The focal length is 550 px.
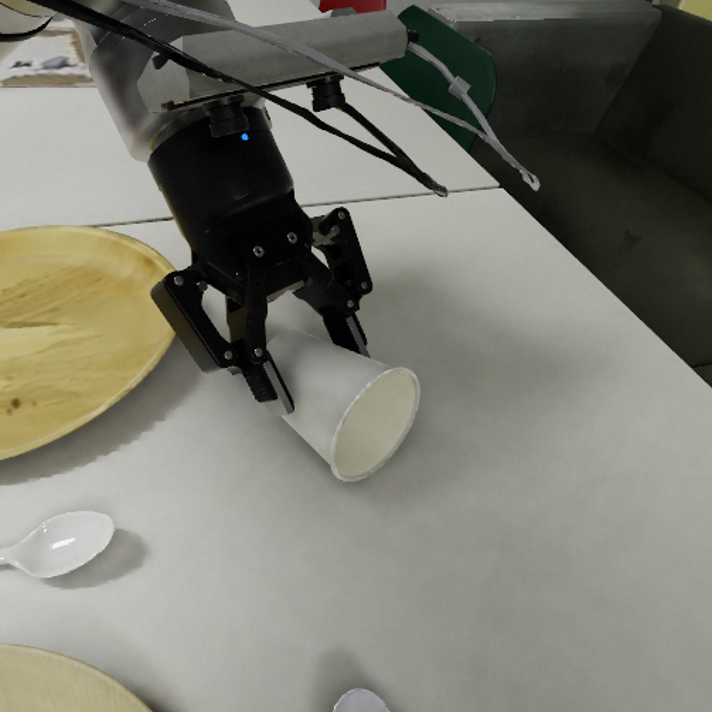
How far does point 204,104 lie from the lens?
0.805 feet

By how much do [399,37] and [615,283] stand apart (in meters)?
1.11

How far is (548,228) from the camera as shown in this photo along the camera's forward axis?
1.42 metres

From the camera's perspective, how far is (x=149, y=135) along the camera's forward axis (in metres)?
0.30

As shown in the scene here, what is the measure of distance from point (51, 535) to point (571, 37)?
1895 millimetres

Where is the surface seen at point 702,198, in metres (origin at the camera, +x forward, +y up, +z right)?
(1.608, 0.410, 0.920)

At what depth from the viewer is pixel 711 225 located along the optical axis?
150.1 centimetres

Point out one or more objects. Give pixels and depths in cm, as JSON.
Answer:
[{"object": "white cup", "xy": [348, 432], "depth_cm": 36.7}]

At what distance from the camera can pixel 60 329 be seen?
0.41m

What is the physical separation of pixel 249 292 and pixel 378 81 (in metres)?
0.72

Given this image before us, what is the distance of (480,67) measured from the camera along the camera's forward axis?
99.7cm

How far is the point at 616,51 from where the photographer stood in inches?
70.22

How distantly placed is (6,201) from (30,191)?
2.8 centimetres

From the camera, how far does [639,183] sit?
1656 millimetres

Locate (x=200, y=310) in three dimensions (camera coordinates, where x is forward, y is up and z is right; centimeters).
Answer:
(29.5, 2.2, -8.8)
